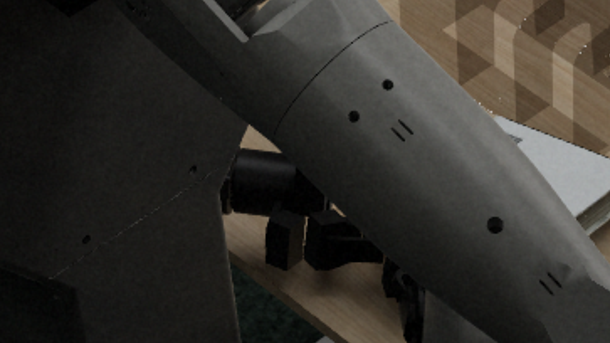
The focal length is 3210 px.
1. Which is closer: the surface at column 177, row 212, the surface at column 315, row 168?
[A] the surface at column 177, row 212
[B] the surface at column 315, row 168
B
2. distance from camera to the surface at column 375, row 308?
[A] 1.86 meters
[B] 4.20 meters
[C] 2.79 meters
C
3. Estimate the camera's range to the surface at column 106, row 318.
[A] 6.44 meters
[B] 4.01 meters
[C] 2.49 meters
[D] 10.35 meters
C
4. Length of the straight line joining the surface at column 106, row 318 and the surface at column 375, row 308?
[A] 0.69 meters
[B] 0.37 meters
[C] 0.20 meters
[D] 1.28 meters
B
5. Given 4 meters, is the surface at column 42, row 155 nearer the camera than that?
[A] No
[B] Yes
B
